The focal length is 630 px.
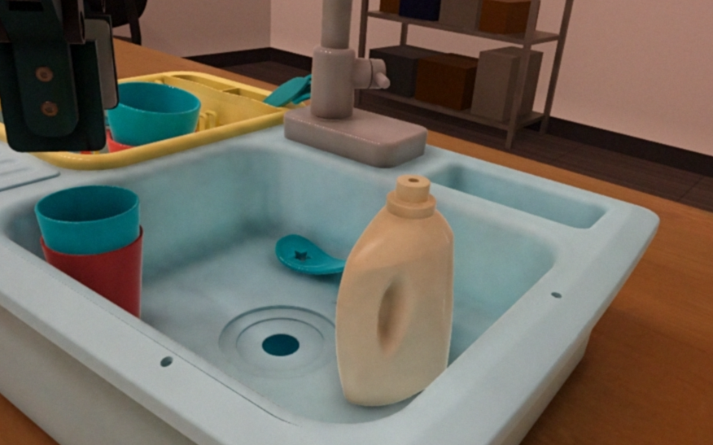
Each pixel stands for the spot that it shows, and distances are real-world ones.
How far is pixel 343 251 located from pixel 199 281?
0.085 m

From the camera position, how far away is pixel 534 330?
8.83 inches

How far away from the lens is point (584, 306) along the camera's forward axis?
0.809 ft

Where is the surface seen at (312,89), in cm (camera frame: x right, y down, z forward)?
(-2.7, -8.2, 39.0)

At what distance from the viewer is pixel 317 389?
279mm

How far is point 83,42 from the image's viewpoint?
21.4 cm

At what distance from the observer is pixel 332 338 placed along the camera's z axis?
1.042 ft

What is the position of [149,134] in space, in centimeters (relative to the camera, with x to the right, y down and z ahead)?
(-12.8, -5.5, 39.7)

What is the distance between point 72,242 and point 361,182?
0.158 metres

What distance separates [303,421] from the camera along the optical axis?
17.5cm

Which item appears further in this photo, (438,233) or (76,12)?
(438,233)

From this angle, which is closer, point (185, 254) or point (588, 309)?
point (588, 309)

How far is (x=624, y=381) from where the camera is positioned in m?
0.363

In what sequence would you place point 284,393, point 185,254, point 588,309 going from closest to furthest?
1. point 588,309
2. point 284,393
3. point 185,254

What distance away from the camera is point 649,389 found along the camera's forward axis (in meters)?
0.358

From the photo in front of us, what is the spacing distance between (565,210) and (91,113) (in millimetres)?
246

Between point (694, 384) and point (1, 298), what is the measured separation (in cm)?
35.9
